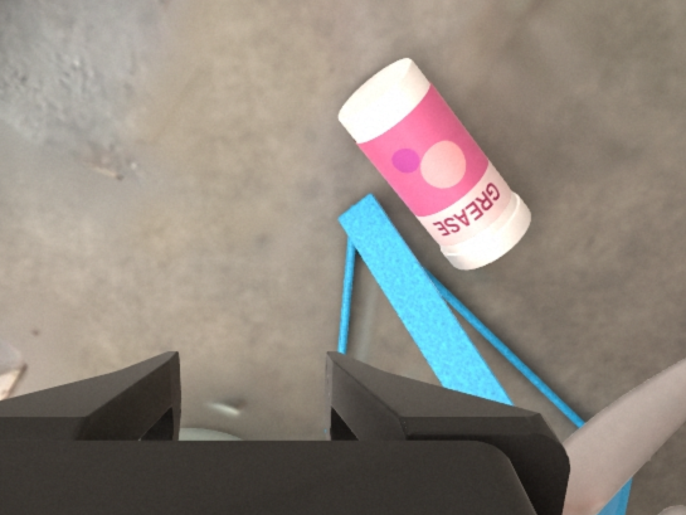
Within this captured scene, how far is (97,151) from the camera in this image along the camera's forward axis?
0.842 meters

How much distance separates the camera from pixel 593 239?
941 mm

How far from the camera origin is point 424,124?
2.525 ft

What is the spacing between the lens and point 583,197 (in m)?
0.918

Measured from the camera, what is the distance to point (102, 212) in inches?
34.26

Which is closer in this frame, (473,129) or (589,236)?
(473,129)

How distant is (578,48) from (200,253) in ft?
1.527

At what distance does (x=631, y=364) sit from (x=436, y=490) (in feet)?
3.285

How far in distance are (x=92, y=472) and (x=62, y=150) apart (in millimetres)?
817

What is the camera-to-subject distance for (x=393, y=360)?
983mm

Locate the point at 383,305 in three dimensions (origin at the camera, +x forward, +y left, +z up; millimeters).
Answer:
(951, -47, -58)

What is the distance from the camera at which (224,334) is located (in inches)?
37.29

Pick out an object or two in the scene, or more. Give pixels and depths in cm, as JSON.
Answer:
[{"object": "blue stand", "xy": [393, 275], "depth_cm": 84.2}, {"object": "pink grease container", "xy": [441, 189], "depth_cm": 79.5}]

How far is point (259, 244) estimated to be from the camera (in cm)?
90.4

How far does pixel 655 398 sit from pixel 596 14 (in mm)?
618

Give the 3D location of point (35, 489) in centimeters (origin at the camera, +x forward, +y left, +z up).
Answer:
(8.2, 3.4, -2.6)

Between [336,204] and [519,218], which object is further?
[336,204]

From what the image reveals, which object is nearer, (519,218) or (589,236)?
(519,218)
